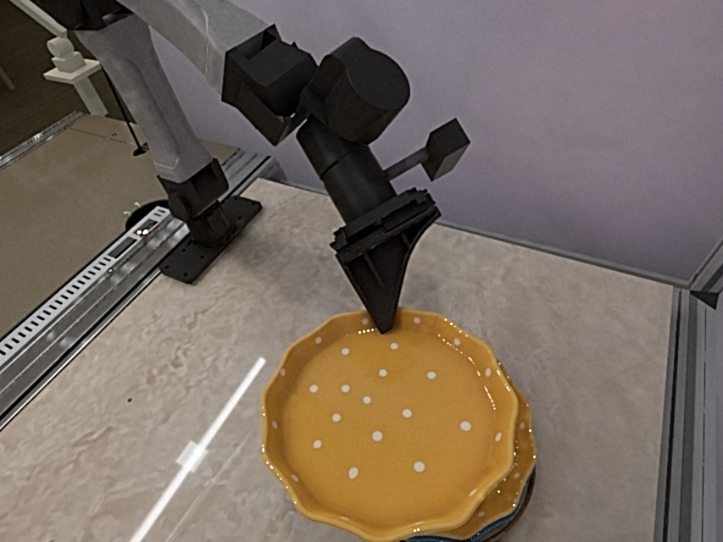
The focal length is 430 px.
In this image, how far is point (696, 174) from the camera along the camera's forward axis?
0.55 m

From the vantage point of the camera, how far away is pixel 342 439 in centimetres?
32.8

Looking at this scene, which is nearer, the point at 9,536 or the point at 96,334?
the point at 9,536

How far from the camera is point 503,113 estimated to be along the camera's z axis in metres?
0.60

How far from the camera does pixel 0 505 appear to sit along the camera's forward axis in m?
0.47

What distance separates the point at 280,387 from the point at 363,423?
2.97 inches

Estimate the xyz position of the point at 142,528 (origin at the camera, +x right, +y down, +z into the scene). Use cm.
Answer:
(-22.9, 27.0, 44.4)

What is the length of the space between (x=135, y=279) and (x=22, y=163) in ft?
1.78

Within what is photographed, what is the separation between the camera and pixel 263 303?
2.062 feet

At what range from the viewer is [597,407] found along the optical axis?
19.17 inches

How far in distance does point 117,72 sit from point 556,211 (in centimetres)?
62.8

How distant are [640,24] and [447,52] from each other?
0.705ft

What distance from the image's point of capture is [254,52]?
0.40m

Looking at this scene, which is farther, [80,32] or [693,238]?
[693,238]

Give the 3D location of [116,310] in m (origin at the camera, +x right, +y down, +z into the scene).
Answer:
(-0.373, 0.060, 0.646)

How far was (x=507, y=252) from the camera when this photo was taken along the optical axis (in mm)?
650

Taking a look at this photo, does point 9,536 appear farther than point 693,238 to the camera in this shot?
No
